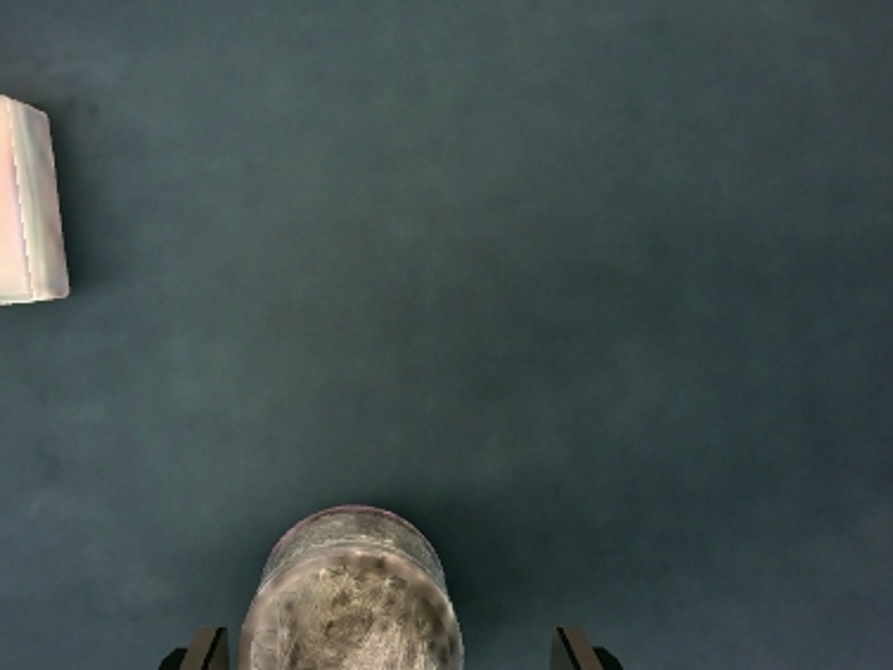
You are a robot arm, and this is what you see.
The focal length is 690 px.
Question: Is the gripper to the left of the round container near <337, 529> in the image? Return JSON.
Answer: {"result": false}

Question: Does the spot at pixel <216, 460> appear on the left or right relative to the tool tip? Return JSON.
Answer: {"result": "left"}

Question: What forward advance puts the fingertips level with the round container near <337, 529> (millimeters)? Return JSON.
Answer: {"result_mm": 12}

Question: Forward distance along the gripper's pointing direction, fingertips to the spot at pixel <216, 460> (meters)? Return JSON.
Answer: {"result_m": 0.029}

